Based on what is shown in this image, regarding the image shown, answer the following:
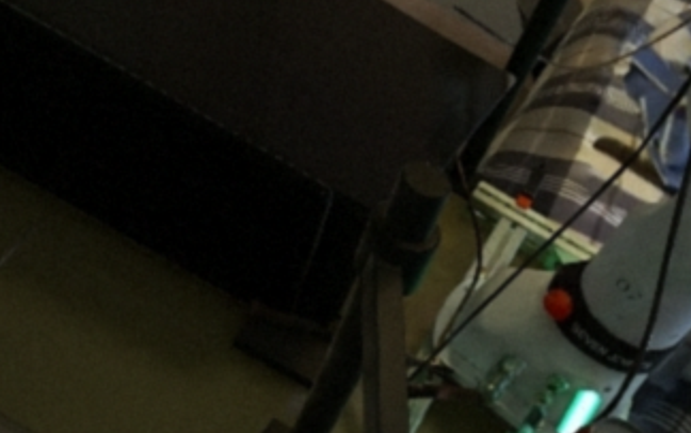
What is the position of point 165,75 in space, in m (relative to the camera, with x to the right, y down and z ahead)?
(-0.166, -0.129, 0.797)

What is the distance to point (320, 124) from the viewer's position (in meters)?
0.777

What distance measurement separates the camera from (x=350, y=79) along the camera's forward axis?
0.830 m

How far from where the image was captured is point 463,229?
101.2 cm

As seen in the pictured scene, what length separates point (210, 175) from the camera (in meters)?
0.741

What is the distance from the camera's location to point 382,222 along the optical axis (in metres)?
0.483

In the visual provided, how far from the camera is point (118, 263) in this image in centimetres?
83.4

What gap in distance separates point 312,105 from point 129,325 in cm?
27.6

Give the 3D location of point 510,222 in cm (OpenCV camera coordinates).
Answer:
(21.0, 0.9, 98.5)

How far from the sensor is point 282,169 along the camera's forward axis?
2.326ft

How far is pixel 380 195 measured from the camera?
73.3 cm

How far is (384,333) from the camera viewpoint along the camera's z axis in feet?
1.444

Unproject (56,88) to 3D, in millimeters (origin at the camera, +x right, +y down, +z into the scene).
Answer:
(-255, -110, 766)
